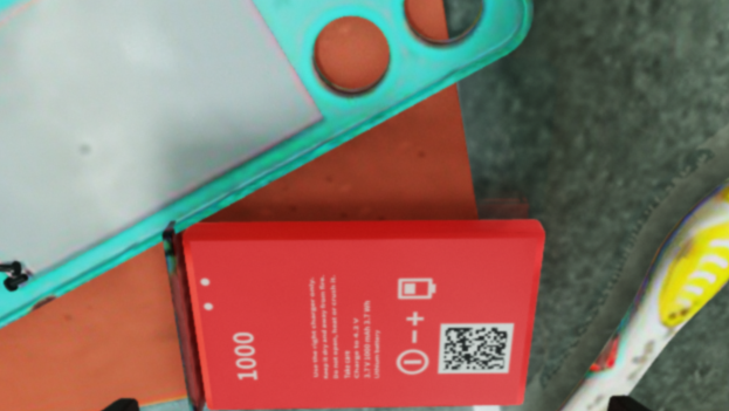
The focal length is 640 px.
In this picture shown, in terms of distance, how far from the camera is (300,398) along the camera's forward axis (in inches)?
5.17

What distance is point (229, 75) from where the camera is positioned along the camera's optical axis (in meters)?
0.106

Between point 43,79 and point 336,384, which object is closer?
point 43,79

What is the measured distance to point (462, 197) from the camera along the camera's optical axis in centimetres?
11.8

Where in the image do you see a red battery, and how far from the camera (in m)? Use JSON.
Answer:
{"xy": [449, 324], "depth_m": 0.123}

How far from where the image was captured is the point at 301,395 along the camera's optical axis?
131 mm

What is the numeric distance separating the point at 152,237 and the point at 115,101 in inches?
1.00

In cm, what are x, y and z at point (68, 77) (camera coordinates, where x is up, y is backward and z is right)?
(2.1, -10.6, -4.9)

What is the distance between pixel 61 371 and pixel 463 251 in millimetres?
90

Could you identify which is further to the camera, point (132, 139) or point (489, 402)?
point (489, 402)

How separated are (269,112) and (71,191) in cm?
3.9

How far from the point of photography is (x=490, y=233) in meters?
0.115

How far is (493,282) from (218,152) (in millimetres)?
56

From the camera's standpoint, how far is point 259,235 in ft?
0.378

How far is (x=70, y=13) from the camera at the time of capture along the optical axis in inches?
3.99

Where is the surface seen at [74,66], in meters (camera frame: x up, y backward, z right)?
(0.023, -0.105, -0.048)

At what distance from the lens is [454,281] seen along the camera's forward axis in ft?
0.390
